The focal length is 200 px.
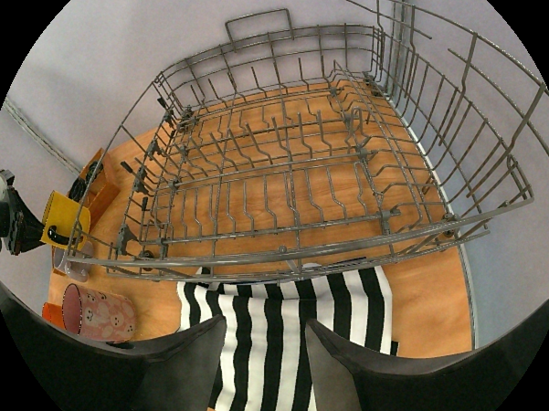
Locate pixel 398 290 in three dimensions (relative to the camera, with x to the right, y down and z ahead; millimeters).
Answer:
(159, 109, 211)

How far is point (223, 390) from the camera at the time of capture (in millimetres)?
181

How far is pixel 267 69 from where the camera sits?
1.371ft

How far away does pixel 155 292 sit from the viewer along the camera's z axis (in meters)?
0.278

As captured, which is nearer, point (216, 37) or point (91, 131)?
point (216, 37)

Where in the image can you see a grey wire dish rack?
[289,255]

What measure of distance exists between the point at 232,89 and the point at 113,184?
386mm

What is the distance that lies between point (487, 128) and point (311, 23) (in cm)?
38.9

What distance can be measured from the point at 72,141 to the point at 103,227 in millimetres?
472

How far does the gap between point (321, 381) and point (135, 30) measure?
0.610m

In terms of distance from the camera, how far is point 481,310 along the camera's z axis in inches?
7.24

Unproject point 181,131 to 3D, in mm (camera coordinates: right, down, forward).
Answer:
(-227, -180, 439)

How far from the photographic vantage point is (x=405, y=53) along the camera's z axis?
0.308 metres

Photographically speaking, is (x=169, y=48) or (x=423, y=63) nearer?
(x=423, y=63)

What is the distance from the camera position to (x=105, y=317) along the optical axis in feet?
0.639

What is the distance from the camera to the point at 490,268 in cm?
18.2

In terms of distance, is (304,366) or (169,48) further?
(169,48)

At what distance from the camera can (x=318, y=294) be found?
0.216m

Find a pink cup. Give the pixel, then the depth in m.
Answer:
(81, 308), 0.161 m
